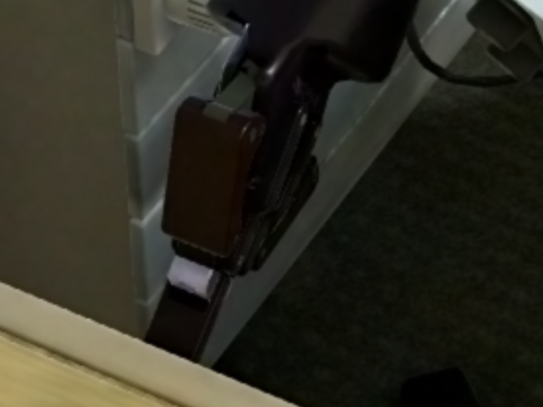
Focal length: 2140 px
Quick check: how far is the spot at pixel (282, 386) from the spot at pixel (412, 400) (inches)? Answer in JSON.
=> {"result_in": 4.1}
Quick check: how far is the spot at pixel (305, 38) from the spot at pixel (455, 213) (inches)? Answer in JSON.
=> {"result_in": 39.3}
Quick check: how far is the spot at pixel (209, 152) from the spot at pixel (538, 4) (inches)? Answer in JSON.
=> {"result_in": 4.9}
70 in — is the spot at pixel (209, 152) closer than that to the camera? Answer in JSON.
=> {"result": true}
